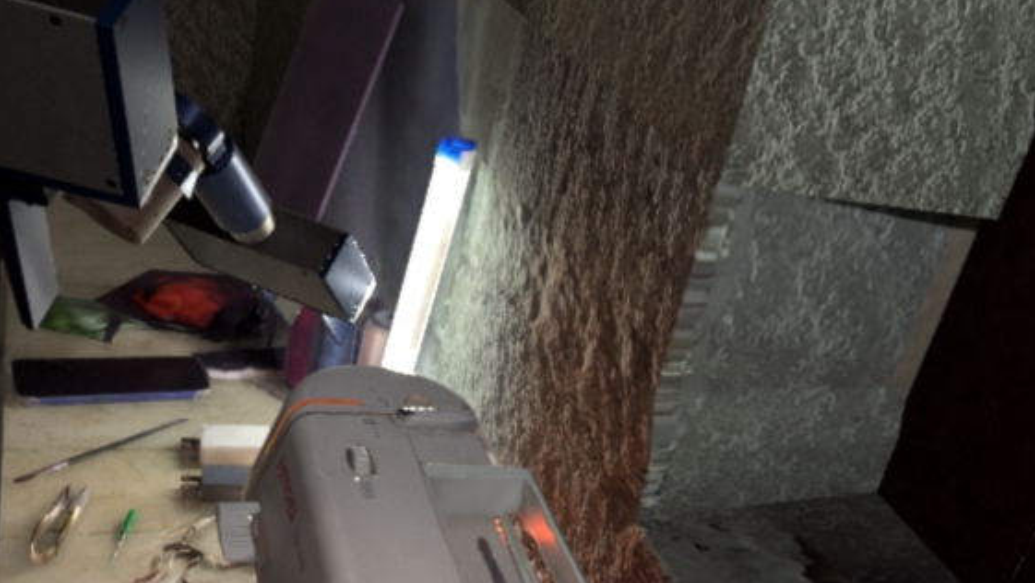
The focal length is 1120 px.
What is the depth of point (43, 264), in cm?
50.5
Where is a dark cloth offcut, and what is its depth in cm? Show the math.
Location: (227, 323)
Opposite edges: (120, 284), (250, 316)
Size in the image = sqrt((250 - 120)^2 + (316 - 284)^2) = 134 px
True size ≈ 15.4 cm
Distance = focal length * true size / size in the image = 1120 * 15.4 / 134 = 128.7 cm
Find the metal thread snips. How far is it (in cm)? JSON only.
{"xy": [72, 513], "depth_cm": 89.6}
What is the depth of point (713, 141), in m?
0.63
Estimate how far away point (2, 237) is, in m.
0.47
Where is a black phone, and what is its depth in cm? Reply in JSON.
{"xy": [78, 373], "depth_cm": 106.5}
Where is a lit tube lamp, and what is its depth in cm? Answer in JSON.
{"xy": [421, 283], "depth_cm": 101.1}
